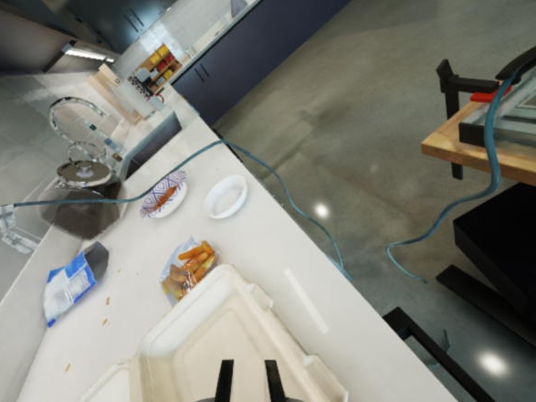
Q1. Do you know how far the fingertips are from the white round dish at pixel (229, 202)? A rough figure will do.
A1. Estimated at 12 inches.

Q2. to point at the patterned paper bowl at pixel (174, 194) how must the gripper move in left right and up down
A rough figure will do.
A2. Move 6 inches left and 5 inches up.

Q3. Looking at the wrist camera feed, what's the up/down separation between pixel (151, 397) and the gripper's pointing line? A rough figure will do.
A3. It's 3 inches down.

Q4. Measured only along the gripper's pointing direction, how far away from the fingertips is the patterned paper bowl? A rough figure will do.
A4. About 14 inches along the axis.

